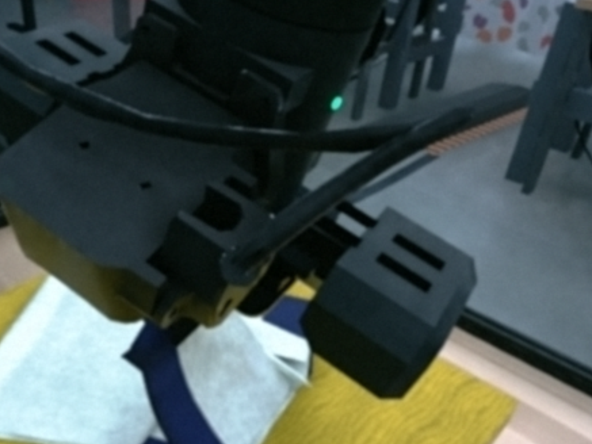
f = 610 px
Checking: how far is the spot at [10, 309] from my camera right now? No need to be exact.
Answer: Around 0.46 m.
Is it the case that the spot at [385, 157] is closer to the camera than the spot at [19, 88]? (yes/no)
Answer: yes
Find the distance between the spot at [19, 88] and the spot at [435, 268]. No need to be exact.
Answer: Somewhere around 0.15 m.
If you stretched a string from the spot at [384, 437] straight to the spot at [385, 157], how long would it be? No need to be exact.
Answer: Roughly 0.32 m in a straight line.
So how far is the spot at [38, 222] from the spot at [10, 309]? No need to be exact.
Answer: 0.37 m
Now determine: the spot at [304, 218] or the spot at [435, 268], which is farther from the camera?
Answer: It would be the spot at [435, 268].
Is the spot at [38, 222] more distant from the camera than 0.07 m? (yes/no)
Answer: yes
